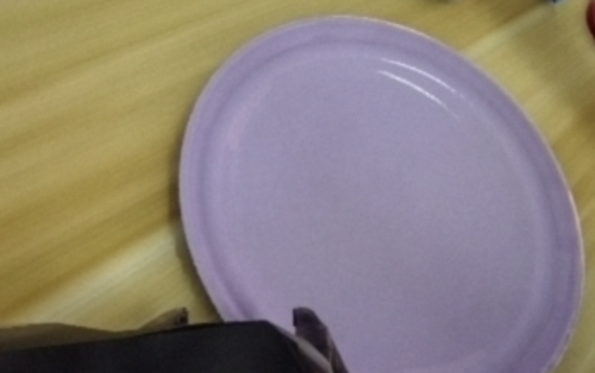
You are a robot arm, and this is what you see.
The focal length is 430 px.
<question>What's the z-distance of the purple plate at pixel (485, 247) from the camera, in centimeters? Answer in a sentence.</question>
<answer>The estimated depth of the purple plate at pixel (485, 247) from the camera is 21.5 cm.</answer>
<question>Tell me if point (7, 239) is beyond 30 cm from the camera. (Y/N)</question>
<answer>N</answer>
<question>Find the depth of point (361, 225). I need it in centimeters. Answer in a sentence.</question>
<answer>The z-distance from the camera to point (361, 225) is 20.0 cm.</answer>
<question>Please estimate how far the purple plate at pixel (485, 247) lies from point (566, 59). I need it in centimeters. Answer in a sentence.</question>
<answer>The 3D distance between the purple plate at pixel (485, 247) and point (566, 59) comes to 18.0 cm.</answer>
